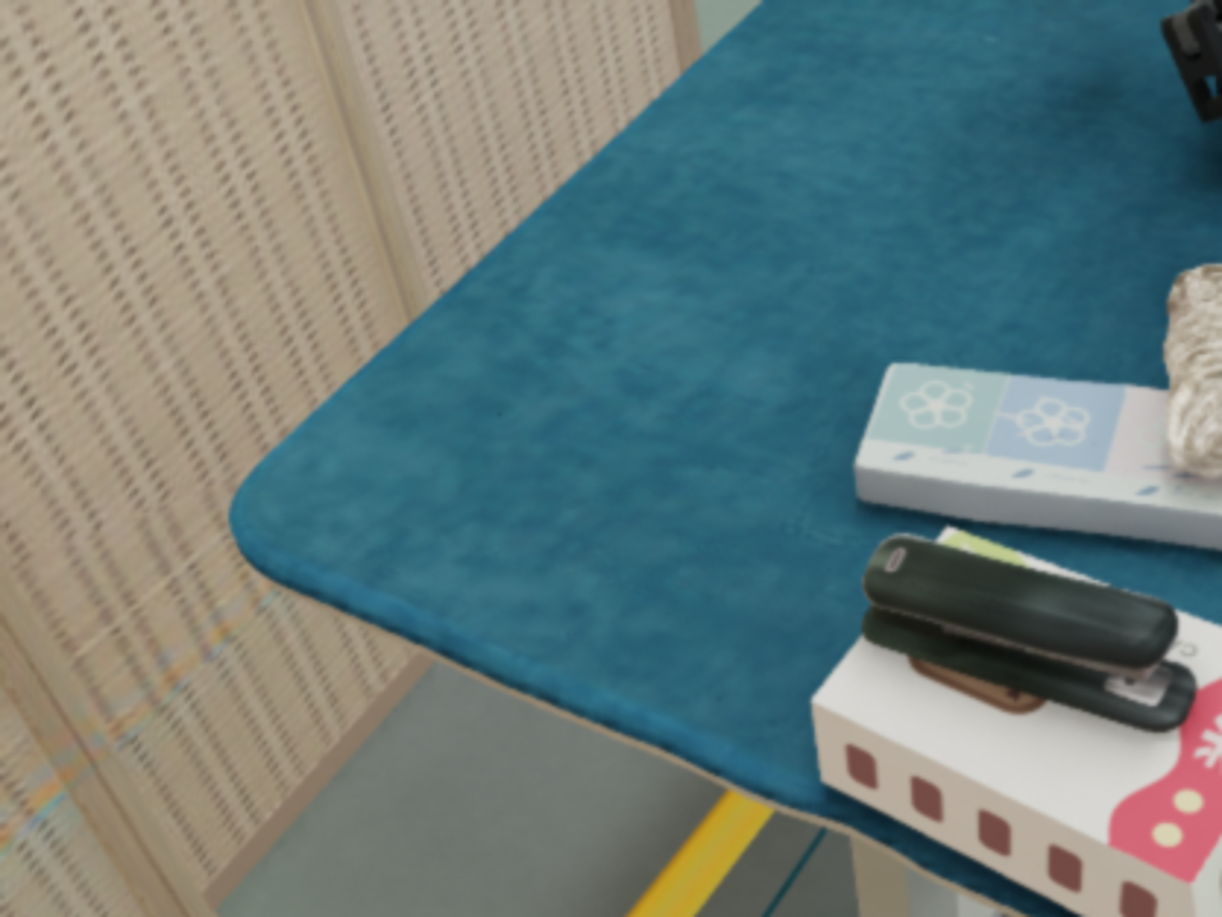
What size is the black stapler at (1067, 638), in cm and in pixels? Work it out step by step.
Physical size ~ 13.0 cm
Edges: (864, 575), (1195, 678)
Apparent size = sqrt((1195 - 864)**2 + (678 - 575)**2) = 347 px
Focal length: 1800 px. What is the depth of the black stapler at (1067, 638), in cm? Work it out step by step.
Distance = focal length * physical size / apparent size = 1800 * 13.0 / 347 = 67.4 cm
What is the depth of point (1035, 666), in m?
0.687
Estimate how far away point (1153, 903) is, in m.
0.643
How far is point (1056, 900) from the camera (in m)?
0.682
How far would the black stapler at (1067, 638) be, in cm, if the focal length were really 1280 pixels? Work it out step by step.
Distance = focal length * physical size / apparent size = 1280 * 13.0 / 347 = 48.0 cm
